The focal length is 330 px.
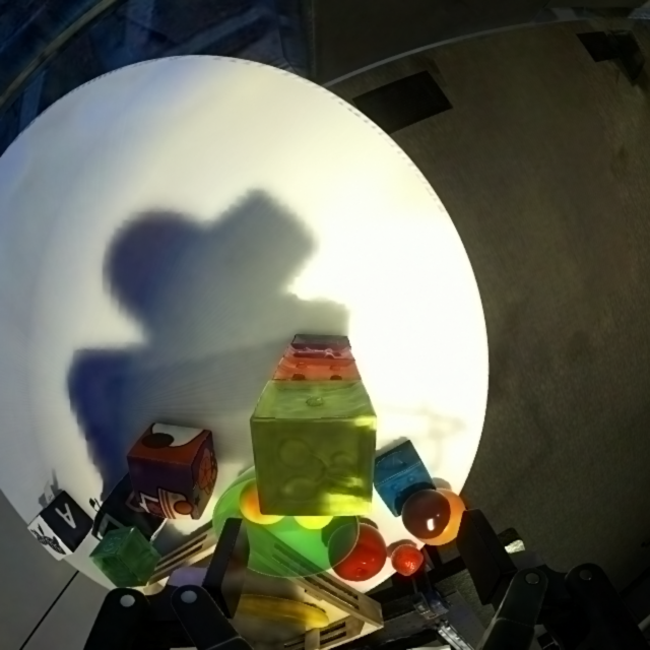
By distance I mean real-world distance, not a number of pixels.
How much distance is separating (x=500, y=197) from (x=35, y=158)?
1.650 metres

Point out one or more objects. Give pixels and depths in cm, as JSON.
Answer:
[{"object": "picture block", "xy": [171, 474], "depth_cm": 28.0}, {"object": "banana", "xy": [289, 614], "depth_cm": 36.8}, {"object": "small red fruit", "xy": [405, 559], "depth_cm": 35.5}, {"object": "yellow block", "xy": [297, 438], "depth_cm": 13.8}, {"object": "dark red toy plum", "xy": [428, 505], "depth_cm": 28.4}, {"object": "green block", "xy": [117, 559], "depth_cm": 24.8}]

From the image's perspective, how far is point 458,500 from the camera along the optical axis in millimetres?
332

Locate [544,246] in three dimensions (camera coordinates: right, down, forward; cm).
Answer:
(108.6, -38.9, 137.2)

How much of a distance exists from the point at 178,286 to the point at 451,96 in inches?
63.02

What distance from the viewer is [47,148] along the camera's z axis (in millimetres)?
305

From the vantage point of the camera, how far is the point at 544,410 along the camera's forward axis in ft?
4.911

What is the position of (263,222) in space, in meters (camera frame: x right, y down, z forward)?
(-0.063, -0.105, 0.329)

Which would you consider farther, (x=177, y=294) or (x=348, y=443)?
(x=177, y=294)

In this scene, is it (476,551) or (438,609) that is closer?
(476,551)

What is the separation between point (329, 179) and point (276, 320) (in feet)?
0.515

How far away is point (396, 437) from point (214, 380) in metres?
0.215

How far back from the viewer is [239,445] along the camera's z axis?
1.192 ft

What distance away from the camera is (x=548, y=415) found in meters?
1.502

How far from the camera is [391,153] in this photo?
1.047ft

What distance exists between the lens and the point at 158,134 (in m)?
0.311

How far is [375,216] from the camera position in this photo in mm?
329

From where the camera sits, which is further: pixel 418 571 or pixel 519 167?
pixel 519 167
